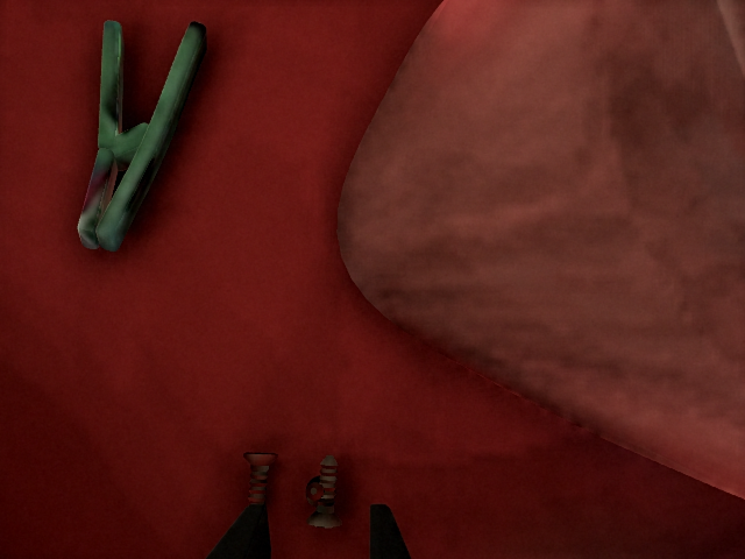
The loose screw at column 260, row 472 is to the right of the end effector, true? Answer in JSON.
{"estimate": false}
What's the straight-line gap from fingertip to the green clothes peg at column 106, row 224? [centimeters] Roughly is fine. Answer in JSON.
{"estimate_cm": 8}
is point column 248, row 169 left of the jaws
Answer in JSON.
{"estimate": true}
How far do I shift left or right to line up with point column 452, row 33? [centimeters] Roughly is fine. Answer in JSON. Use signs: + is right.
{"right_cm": 2}
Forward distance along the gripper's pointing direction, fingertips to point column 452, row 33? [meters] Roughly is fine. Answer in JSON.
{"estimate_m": 0.04}
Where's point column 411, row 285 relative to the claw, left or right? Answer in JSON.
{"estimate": "right"}
